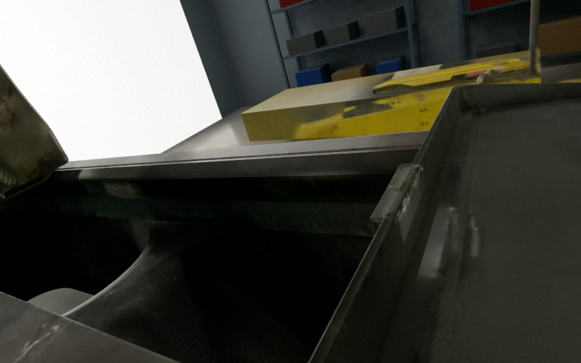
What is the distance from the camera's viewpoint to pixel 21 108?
18.20 inches

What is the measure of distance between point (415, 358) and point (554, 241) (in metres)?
0.063

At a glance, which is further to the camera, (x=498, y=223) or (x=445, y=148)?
(x=445, y=148)

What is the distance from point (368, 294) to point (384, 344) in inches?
0.72

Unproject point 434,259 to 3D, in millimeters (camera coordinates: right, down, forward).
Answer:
(49, 27, 112)

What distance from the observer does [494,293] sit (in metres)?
0.094

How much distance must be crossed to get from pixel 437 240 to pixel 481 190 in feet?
0.127

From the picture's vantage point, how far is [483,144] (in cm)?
17.8

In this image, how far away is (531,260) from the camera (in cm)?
10.2

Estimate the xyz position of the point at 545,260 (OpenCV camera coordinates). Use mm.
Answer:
(78, 24, 100)

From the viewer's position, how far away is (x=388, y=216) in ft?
0.336

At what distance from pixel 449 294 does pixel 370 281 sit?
33 millimetres

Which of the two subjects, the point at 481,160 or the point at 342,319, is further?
the point at 481,160

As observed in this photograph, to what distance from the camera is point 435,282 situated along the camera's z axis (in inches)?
4.08

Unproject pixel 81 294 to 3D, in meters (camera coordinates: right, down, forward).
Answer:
(-0.660, 0.356, 1.034)

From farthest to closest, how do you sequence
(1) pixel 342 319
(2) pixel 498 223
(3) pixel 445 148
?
1. (3) pixel 445 148
2. (2) pixel 498 223
3. (1) pixel 342 319

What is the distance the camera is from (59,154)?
0.502m

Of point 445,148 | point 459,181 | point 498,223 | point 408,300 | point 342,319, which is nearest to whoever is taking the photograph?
point 342,319

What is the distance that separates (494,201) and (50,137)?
0.576 meters

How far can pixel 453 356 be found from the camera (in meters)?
0.082

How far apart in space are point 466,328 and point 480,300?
0.011 m

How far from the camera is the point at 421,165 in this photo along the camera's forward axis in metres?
0.131

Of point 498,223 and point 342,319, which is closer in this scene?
point 342,319
